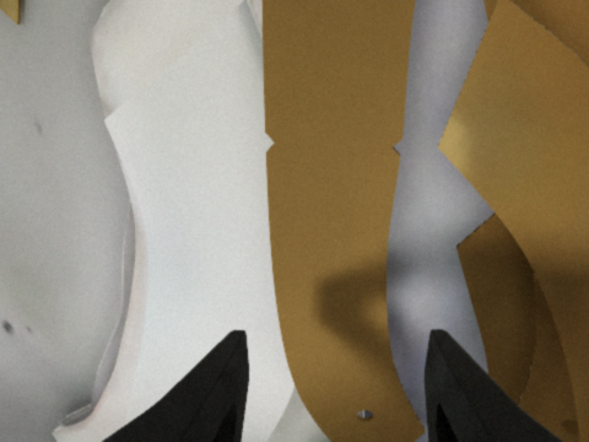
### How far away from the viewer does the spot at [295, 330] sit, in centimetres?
roughly 14.5 cm

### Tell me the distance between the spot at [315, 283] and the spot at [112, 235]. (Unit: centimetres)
roughly 8.2 cm

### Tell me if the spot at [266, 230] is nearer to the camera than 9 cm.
no

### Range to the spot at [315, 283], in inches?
roughly 5.4 in

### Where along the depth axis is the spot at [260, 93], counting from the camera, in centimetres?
roughly 12.0 cm

